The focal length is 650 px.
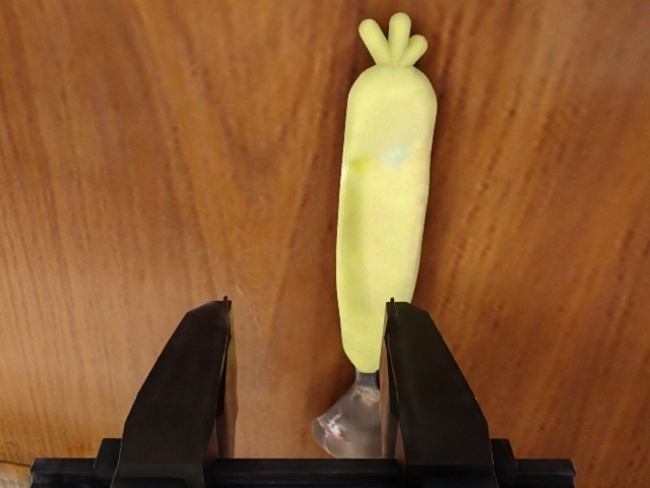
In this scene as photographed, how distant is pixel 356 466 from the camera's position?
119 millimetres

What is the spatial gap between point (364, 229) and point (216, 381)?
0.05 meters

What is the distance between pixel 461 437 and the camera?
0.372 feet

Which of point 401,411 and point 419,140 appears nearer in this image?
point 401,411

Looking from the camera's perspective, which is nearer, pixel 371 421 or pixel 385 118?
pixel 385 118

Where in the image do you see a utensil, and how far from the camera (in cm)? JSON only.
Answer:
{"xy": [396, 182], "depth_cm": 14.9}

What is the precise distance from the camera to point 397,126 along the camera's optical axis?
0.14 metres

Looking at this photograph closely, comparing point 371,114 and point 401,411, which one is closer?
point 401,411

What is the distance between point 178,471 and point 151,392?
18 mm

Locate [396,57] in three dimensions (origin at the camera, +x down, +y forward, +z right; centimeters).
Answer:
(-4.0, 13.9, 1.5)

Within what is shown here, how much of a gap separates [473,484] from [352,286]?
0.07 m

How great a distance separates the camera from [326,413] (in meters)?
0.20

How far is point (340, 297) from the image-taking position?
0.562ft

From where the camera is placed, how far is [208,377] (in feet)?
0.41

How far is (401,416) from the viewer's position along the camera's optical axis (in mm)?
118

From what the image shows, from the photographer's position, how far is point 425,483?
0.361 feet

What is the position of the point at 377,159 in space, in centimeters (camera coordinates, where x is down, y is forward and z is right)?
(-1.9, 14.6, 1.2)

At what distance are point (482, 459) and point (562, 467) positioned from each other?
1.9 centimetres
